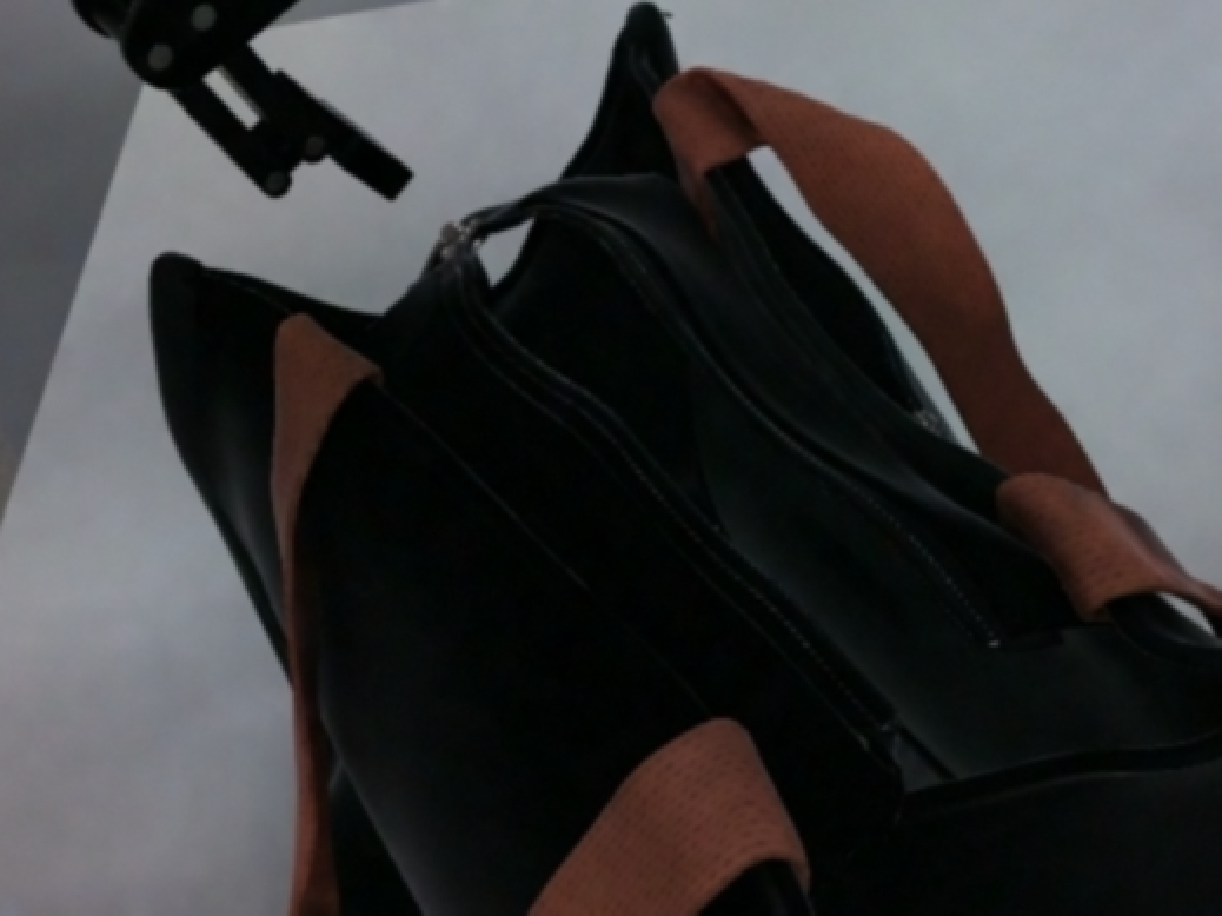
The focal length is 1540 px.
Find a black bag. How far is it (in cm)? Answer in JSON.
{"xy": [688, 745], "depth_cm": 21.4}
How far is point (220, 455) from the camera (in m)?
0.34
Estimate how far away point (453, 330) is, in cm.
29.1
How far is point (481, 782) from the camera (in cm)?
25.5
